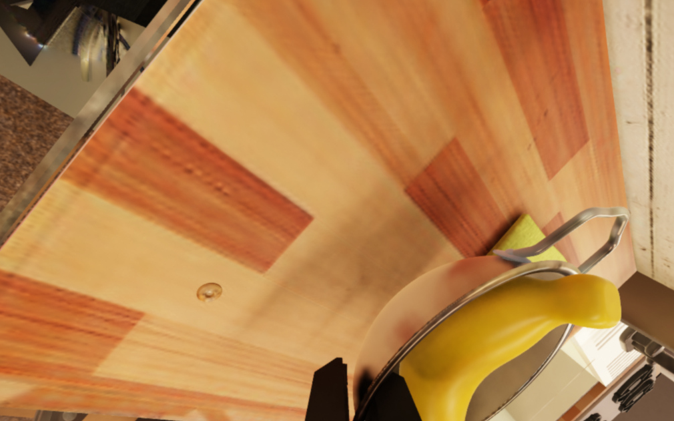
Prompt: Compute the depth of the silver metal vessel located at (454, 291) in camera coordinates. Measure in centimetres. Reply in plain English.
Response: The silver metal vessel located at (454, 291) has a depth from the camera of 8.6 centimeters.

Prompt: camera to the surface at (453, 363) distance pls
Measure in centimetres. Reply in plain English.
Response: The image puts the surface at (453, 363) at a depth of 10.3 centimeters.

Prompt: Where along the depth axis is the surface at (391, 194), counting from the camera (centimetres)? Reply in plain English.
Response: The distance between the camera and the surface at (391, 194) comes out to 12.3 centimeters.

